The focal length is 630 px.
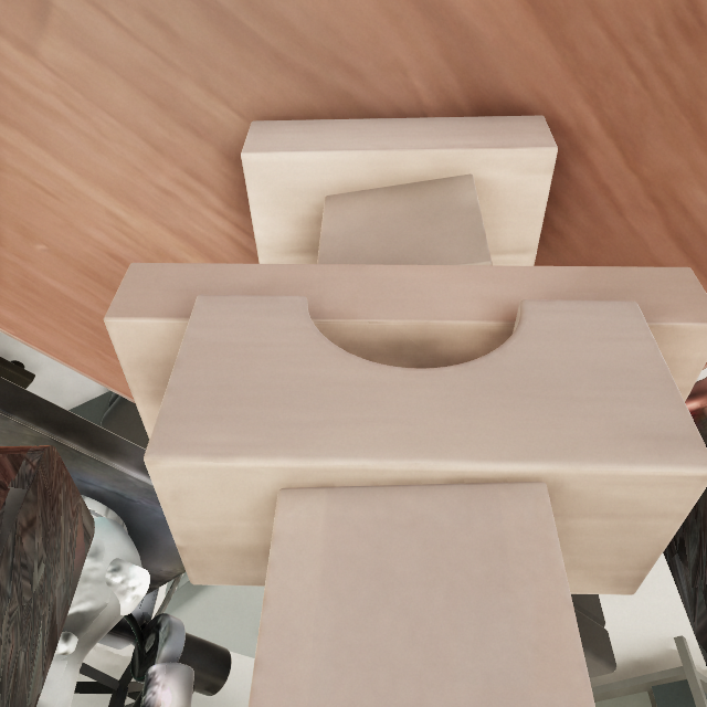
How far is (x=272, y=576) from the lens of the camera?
6.1cm

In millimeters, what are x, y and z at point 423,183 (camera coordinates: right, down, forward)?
(14, -33, 122)

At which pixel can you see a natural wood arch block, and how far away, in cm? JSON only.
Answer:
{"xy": [570, 359], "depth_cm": 7.7}

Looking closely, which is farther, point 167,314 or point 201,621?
point 201,621

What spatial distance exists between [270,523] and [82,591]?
246mm

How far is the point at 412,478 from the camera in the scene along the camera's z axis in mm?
68

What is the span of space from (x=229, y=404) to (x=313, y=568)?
21mm

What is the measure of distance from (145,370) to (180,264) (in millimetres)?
18

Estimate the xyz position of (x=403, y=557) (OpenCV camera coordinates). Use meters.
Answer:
(0.005, 0.020, 0.062)

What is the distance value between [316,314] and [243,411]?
2.5 cm

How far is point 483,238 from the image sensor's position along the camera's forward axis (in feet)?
0.346

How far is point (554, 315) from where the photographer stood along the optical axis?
0.274 feet

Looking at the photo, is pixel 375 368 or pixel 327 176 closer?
pixel 375 368

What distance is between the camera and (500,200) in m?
0.126

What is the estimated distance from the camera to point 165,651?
324mm

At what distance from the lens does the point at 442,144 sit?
4.73 inches

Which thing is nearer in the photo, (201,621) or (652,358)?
(652,358)

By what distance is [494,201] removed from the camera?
12.6 centimetres
